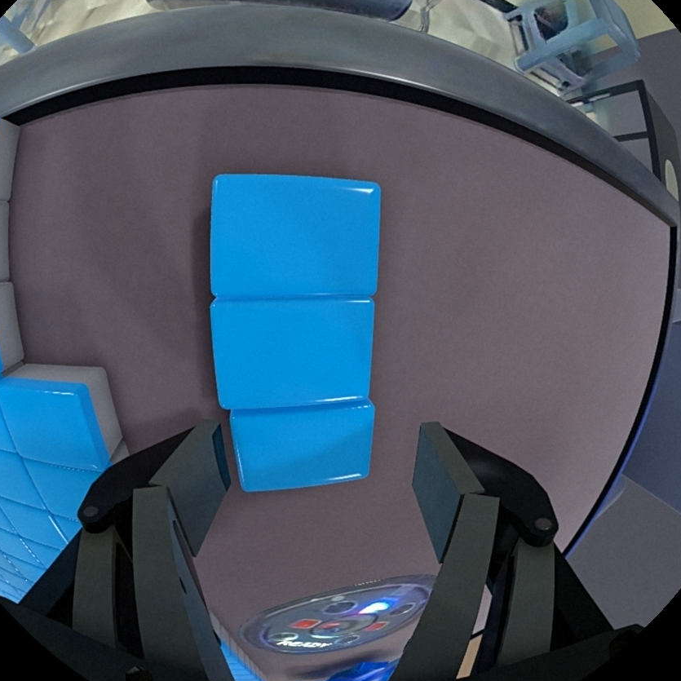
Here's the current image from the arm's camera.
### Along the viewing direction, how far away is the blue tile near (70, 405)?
7.8 cm

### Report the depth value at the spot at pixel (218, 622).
17.5 cm

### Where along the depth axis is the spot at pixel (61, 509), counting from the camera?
8.7 cm

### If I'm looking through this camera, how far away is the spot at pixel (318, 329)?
9.4 cm

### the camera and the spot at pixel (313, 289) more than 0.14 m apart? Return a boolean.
false

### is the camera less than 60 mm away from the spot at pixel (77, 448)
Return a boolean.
false

